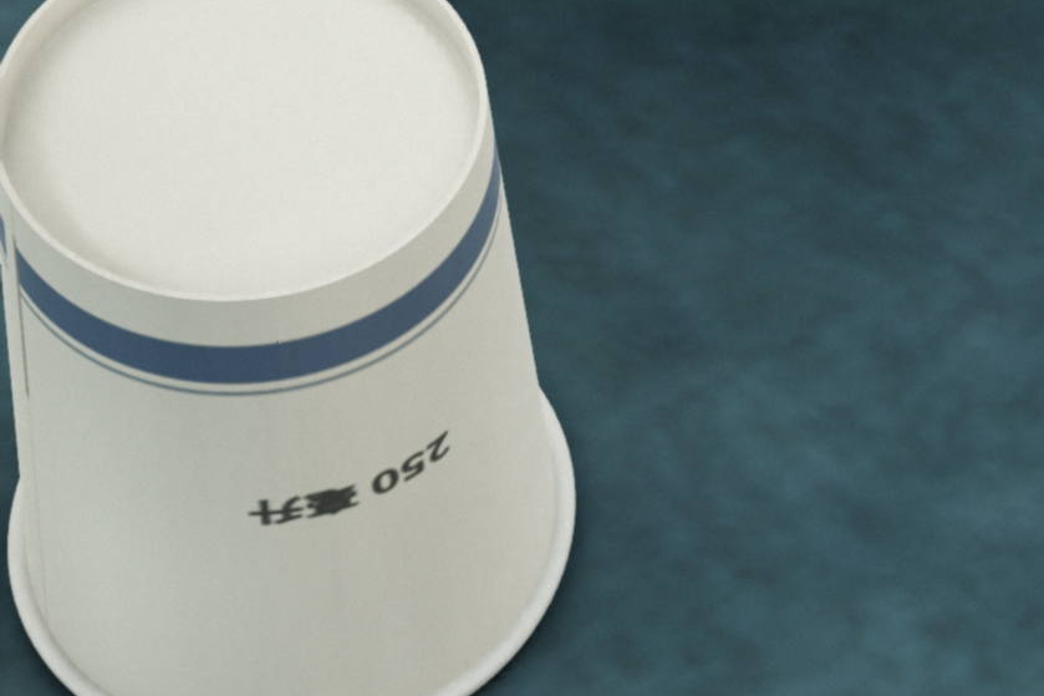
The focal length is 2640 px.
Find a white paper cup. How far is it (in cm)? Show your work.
Location: (349, 308)
Edges: (8, 347), (529, 334)
Size in pixels = sqrt((529 - 8)^2 + (347 - 334)^2) = 521 px
Physical size: about 6.0 cm
Distance from the camera = focal length * physical size / size in pixels = 2640 * 6.0 / 521 = 30.4 cm
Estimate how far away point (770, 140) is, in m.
0.399
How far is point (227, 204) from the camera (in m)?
0.285
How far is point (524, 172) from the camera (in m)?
0.394
